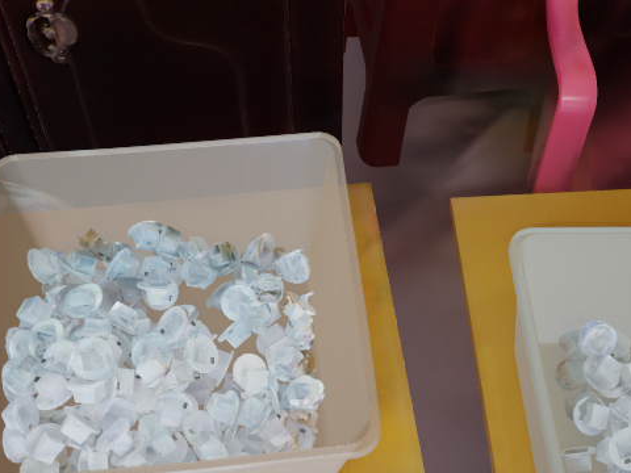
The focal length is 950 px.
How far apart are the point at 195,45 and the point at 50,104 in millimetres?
185

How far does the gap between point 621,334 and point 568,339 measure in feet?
0.151

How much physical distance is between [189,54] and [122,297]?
381 millimetres

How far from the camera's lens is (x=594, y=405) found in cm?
80.9

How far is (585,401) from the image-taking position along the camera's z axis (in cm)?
82.1

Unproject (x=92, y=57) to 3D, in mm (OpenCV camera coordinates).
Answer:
(-249, -201, 1070)

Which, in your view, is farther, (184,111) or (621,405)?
(184,111)

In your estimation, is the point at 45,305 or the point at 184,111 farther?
the point at 184,111

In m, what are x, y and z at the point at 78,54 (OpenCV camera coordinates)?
(-0.263, -0.202, 1.063)

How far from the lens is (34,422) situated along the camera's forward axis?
0.756m

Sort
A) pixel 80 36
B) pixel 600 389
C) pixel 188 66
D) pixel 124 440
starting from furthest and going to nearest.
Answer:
pixel 188 66 → pixel 80 36 → pixel 600 389 → pixel 124 440

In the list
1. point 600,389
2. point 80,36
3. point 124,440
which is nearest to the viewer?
point 124,440

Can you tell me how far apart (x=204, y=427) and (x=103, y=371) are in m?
0.109

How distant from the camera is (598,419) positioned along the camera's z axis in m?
0.807

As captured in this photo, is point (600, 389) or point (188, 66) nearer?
point (600, 389)

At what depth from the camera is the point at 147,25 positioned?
3.442 ft

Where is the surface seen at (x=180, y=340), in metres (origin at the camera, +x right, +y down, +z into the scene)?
(-0.111, 0.086, 0.788)

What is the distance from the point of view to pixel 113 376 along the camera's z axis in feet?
2.470

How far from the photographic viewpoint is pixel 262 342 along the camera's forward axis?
0.872 meters

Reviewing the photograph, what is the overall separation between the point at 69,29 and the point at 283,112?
29.3 cm

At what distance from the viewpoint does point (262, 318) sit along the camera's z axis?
32.89 inches

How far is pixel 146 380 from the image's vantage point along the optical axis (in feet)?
2.466

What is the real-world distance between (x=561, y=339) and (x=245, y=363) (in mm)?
286
